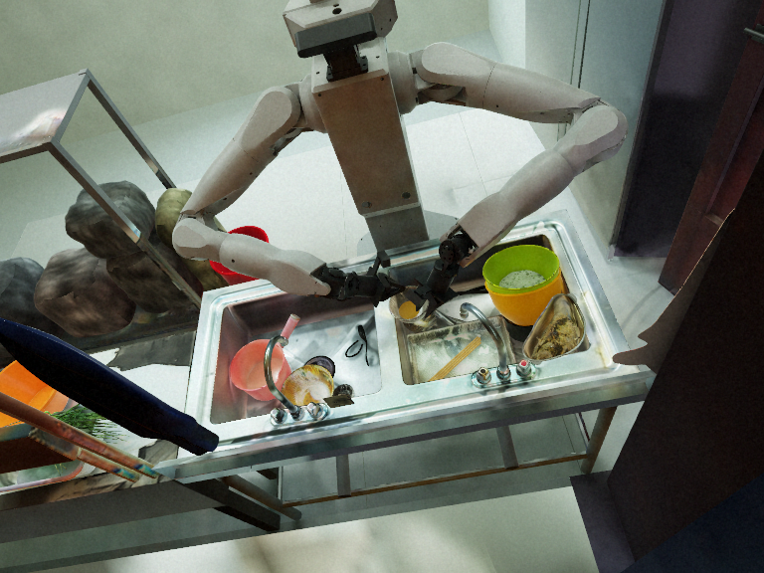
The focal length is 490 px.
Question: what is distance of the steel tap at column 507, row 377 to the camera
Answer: 1.22 m

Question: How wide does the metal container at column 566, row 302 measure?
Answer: 0.13 m

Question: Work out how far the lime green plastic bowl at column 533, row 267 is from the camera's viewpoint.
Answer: 1.49 m

